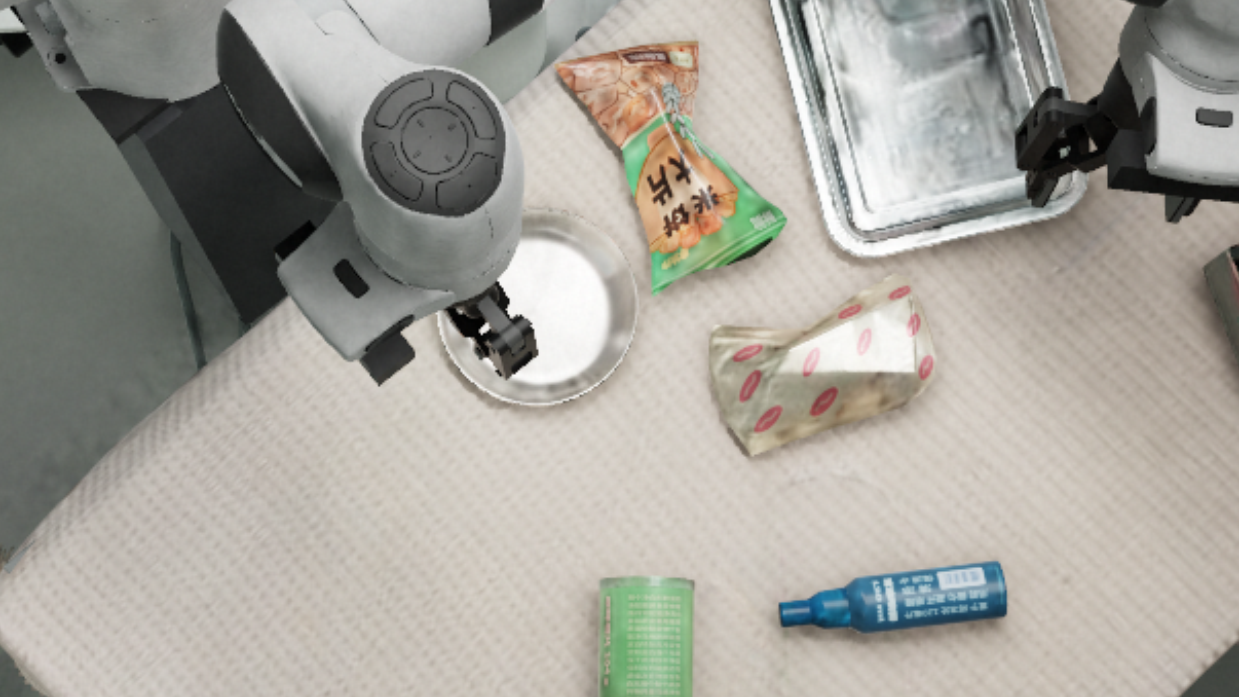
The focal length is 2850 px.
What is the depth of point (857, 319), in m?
1.949
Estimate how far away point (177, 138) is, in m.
2.064
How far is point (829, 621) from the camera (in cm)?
192.7
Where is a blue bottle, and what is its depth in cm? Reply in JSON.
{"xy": [954, 582], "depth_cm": 192.1}
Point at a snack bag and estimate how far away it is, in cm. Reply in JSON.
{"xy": [730, 225], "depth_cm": 196.3}
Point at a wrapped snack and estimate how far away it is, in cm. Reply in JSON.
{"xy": [759, 387], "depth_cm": 195.5}
